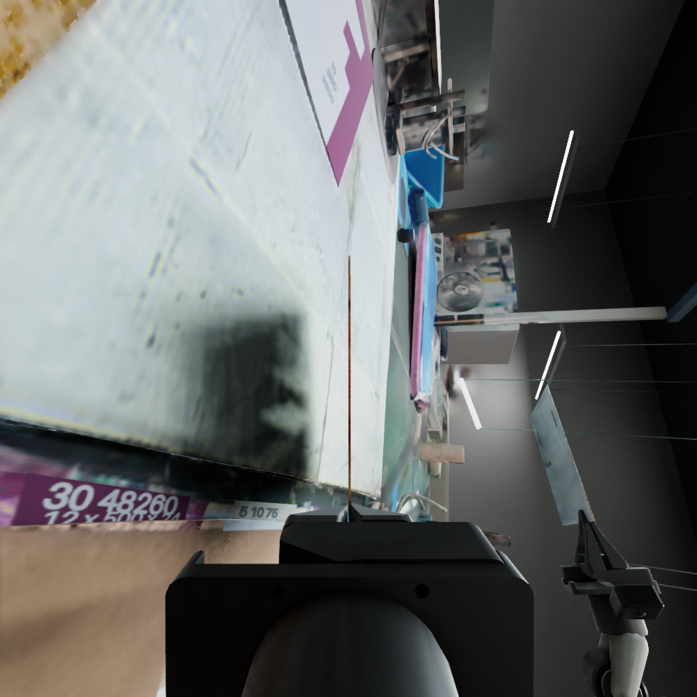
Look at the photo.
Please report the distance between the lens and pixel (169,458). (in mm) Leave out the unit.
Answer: 206
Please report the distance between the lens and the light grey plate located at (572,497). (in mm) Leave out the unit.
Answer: 566
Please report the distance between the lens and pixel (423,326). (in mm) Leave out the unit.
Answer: 1267
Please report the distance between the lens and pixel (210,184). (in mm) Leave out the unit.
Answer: 234
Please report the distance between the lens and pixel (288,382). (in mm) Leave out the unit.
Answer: 330
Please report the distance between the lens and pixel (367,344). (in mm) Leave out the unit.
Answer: 621
